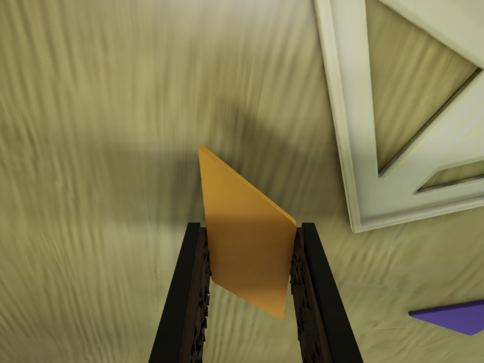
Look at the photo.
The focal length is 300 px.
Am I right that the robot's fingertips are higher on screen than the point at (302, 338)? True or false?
True.
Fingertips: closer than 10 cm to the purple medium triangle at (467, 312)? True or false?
False.
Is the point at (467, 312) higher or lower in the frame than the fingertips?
Lower.
